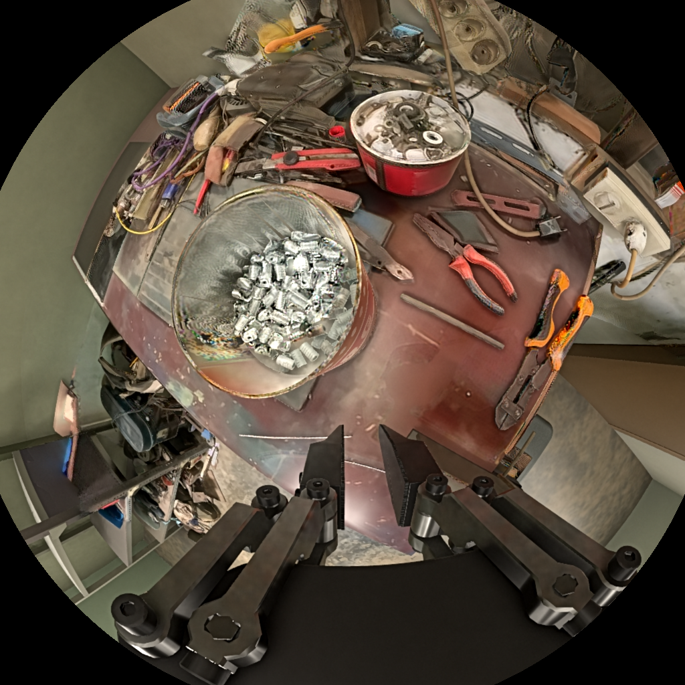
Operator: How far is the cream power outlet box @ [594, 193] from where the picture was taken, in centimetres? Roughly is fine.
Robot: 17
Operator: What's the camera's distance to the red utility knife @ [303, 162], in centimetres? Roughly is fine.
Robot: 29
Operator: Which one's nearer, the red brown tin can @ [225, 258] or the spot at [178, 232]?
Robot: red brown tin can @ [225, 258]
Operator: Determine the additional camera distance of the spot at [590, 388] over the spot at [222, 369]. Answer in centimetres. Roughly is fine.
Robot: 60
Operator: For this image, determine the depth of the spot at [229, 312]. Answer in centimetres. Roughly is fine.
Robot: 25
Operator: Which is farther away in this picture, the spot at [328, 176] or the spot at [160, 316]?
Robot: spot at [160, 316]
